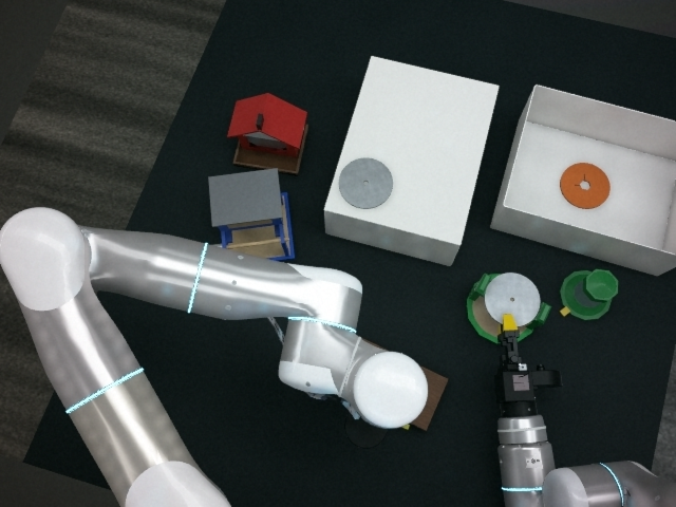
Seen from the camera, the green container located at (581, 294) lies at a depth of 4.3 feet.
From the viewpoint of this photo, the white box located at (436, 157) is 4.3 feet away.
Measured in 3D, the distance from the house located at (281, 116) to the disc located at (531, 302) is 2.1 feet.
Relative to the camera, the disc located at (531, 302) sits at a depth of 4.2 feet.
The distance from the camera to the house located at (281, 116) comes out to 4.5 feet.
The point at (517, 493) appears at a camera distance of 3.8 feet.
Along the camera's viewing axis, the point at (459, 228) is 4.1 feet out.
